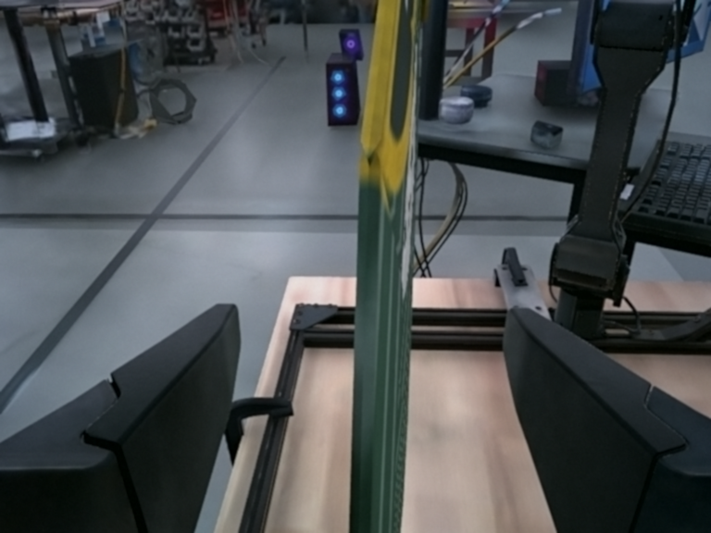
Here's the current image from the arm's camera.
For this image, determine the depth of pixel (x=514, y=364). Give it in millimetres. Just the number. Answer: 110
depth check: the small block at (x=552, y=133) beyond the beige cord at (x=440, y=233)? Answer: nope
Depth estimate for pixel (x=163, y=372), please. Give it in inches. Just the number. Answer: 3
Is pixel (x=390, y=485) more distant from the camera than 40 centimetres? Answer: nope
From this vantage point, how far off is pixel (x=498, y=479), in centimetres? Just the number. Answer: 58
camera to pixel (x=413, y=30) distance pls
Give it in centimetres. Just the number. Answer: 21
